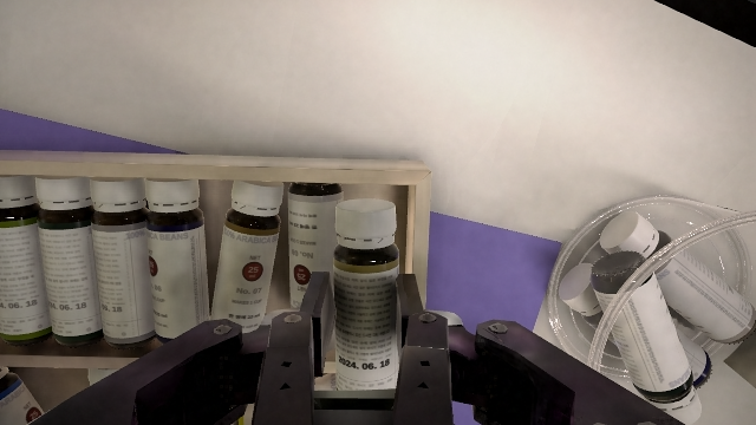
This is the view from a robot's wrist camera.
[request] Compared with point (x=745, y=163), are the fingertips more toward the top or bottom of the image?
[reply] Bottom
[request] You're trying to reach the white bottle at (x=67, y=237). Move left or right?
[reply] Left
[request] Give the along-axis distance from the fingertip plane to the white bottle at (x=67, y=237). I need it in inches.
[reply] Approx. 1.2 inches
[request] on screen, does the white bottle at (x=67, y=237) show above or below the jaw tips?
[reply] Above
